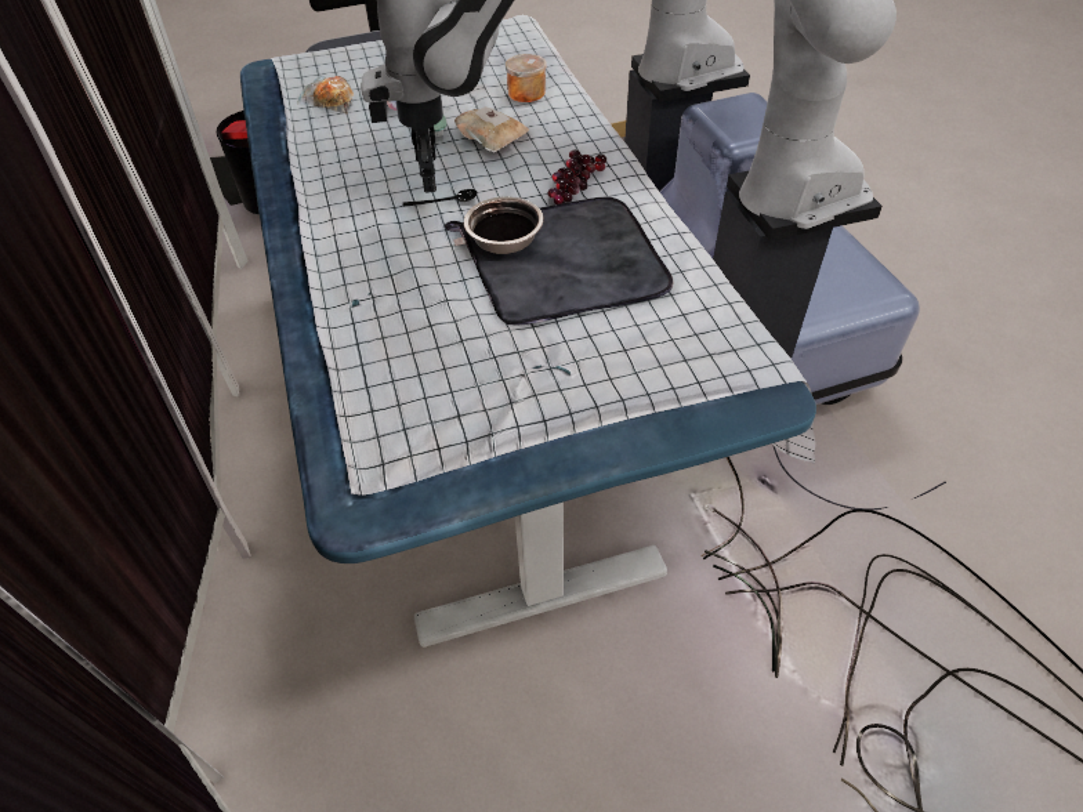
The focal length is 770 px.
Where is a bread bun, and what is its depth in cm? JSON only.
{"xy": [322, 97], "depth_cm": 163.1}
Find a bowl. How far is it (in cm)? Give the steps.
Location: (520, 224)
Edge pixels: (464, 225), (541, 225)
Size in pixels = 541 - 464 = 77 px
Real size ~ 12.9 cm
Depth = focal length * real size / size in pixels = 770 * 12.9 / 77 = 129.0 cm
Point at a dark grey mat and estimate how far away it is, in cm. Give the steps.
Location: (565, 275)
Edge pixels: (479, 274), (652, 245)
Size in pixels = sqrt((652 - 479)**2 + (274 - 245)**2) = 175 px
Real size ~ 29.4 cm
Depth = focal length * real size / size in pixels = 770 * 29.4 / 175 = 129.4 cm
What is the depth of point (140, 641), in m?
1.22
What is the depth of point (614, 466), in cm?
100.1
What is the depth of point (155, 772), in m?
0.94
